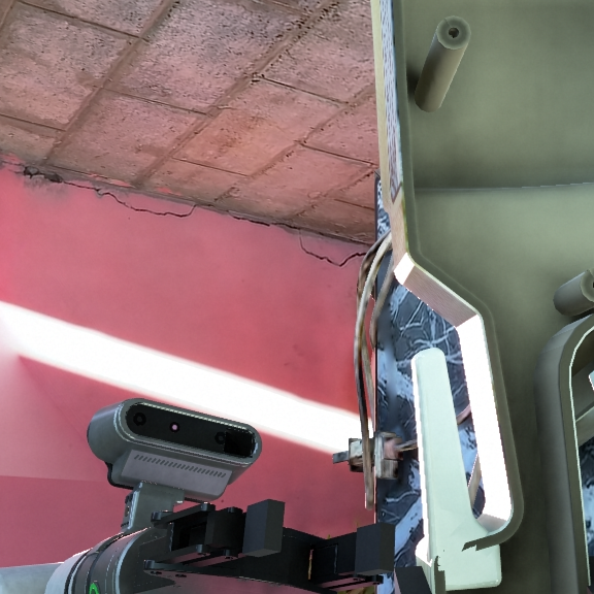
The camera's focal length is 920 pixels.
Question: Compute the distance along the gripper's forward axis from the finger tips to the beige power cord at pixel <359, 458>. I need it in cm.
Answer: 37.0 cm.

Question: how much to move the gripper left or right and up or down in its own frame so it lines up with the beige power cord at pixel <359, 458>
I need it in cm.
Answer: 0.3 cm left, 8.2 cm down.

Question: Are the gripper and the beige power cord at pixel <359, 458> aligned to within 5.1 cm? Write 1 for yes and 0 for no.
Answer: 0

